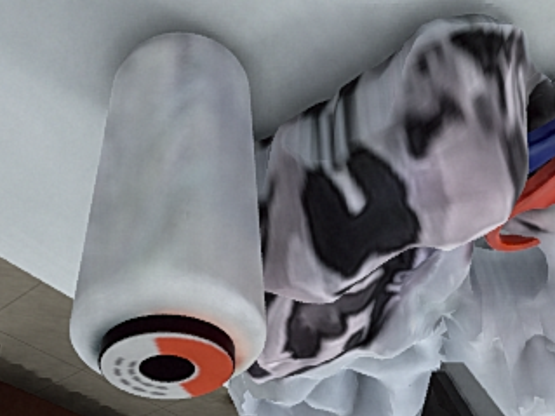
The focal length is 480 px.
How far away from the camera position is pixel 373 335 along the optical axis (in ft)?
0.698

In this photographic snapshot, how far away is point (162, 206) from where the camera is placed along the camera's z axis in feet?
0.339

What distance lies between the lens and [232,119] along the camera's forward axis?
13.7 centimetres

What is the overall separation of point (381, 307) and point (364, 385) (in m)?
0.073

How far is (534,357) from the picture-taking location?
23.2 centimetres

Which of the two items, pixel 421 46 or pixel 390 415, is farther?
pixel 390 415

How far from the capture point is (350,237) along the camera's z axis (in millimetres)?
151

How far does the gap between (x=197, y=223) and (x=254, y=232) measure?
0.77 inches

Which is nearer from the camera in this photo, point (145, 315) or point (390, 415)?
point (145, 315)

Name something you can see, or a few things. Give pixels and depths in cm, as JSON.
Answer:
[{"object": "white roll", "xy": [167, 117], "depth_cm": 12.4}]

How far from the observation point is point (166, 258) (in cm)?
9.4

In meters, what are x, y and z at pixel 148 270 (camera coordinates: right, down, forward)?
(-0.026, 0.012, 0.092)

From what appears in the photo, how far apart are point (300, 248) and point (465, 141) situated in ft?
0.184

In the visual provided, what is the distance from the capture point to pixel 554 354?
0.234 meters

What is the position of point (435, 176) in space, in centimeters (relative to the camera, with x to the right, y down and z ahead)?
(4.2, -1.0, 14.6)

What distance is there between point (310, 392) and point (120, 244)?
18.1 cm

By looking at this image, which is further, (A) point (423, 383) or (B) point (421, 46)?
(A) point (423, 383)

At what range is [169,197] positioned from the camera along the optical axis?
10.5cm
